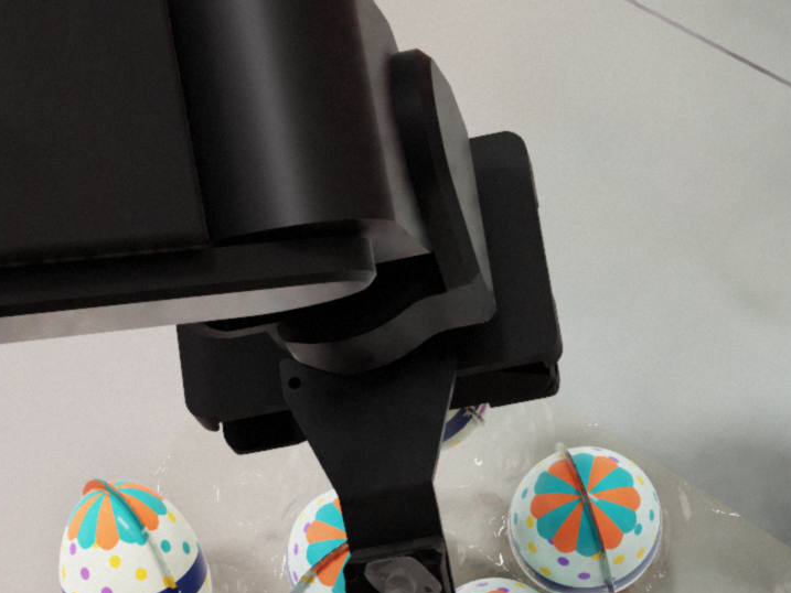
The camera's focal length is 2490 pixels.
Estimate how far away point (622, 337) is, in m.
0.852
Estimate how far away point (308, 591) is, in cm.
79.8
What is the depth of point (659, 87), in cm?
87.5
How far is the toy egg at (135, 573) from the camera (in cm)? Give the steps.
True size ≈ 4.9 cm
Opposite edges: (59, 573), (209, 573)
Apparent size = 209 − 59 = 150 px
Distance = focal length × true size / apparent size = 2490 × 4.9 / 150 = 81.3 cm
